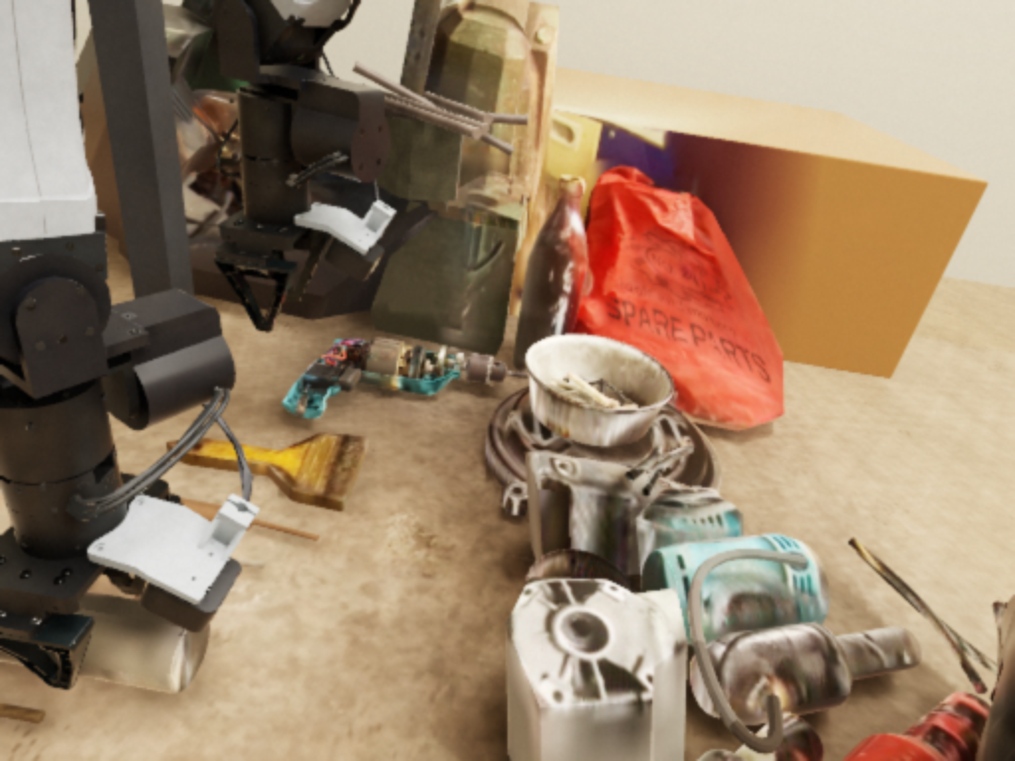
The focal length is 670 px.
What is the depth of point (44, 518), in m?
0.36
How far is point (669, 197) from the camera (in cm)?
89.1
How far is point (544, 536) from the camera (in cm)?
55.0
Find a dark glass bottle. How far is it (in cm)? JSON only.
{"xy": [554, 280], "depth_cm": 80.6}
